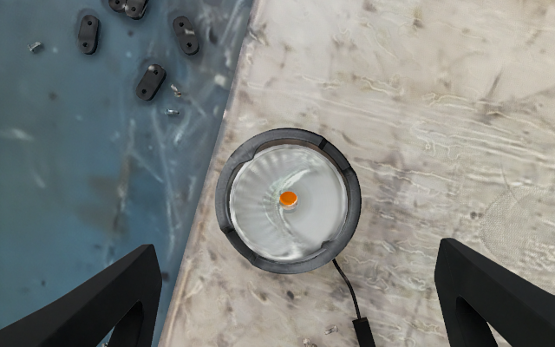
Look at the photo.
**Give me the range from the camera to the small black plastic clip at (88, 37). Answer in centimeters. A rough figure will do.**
About 23 centimeters

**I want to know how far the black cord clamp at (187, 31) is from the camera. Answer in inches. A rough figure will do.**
About 9 inches

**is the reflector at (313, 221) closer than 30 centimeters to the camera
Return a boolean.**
True

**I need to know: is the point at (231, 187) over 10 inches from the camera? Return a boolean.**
False

